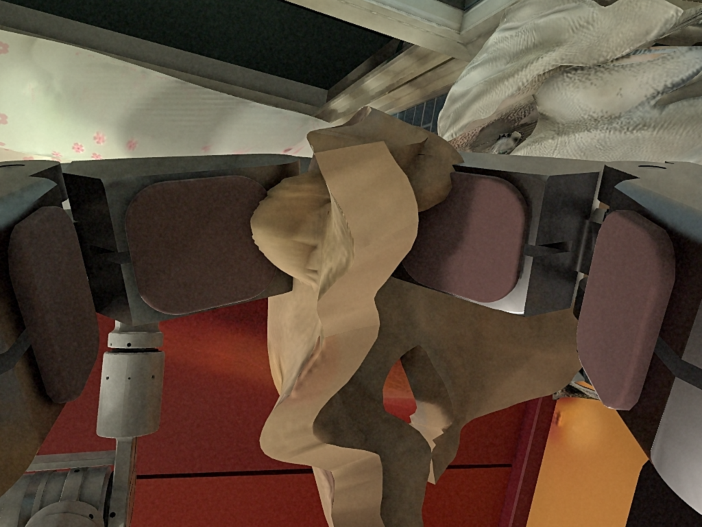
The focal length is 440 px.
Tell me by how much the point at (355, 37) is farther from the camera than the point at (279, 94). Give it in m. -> 0.380 m.
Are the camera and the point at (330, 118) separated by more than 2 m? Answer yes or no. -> No.
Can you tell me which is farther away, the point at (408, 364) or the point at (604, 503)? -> The point at (604, 503).
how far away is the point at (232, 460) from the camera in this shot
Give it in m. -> 1.128 m.
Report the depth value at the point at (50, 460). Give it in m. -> 0.665 m.
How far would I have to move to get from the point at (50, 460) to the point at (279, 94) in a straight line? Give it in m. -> 1.174 m.
